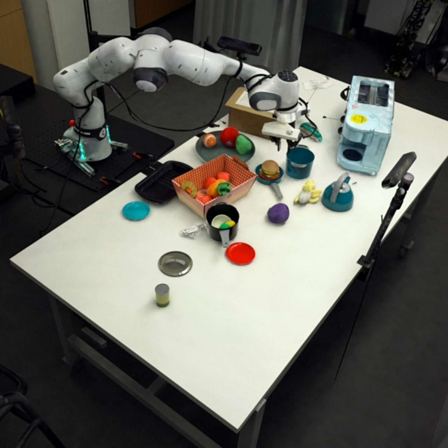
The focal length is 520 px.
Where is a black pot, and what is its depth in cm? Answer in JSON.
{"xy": [233, 215], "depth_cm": 181.1}
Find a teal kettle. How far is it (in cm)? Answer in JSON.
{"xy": [328, 196], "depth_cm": 192.3}
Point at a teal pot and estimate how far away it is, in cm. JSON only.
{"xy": [299, 160], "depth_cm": 212.4}
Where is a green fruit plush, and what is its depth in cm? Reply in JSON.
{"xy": [240, 140], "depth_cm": 212.6}
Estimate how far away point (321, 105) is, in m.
2.498
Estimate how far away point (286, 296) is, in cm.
162.7
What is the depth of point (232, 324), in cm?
153.8
